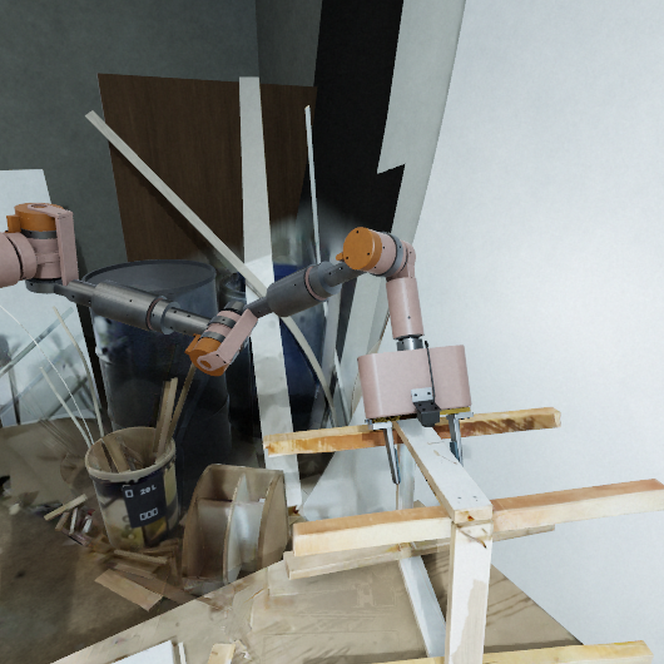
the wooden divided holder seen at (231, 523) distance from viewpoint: 5.4 feet
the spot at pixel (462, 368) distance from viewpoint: 2.2 feet
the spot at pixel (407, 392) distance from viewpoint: 2.2 feet
